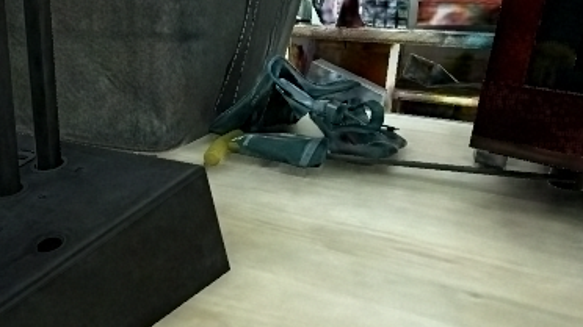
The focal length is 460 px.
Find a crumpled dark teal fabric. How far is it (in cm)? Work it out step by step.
Pixel: (262, 100)
Edges: (240, 100), (401, 136)
Apparent size = sqrt((401 - 240)^2 + (136 - 100)^2) = 165 px
Real size: about 14.3 cm
Distance = focal length * real size / apparent size = 460 * 14.3 / 165 = 39.9 cm
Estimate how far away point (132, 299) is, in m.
0.16
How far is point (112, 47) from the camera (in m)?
0.35
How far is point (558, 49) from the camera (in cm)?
26.6
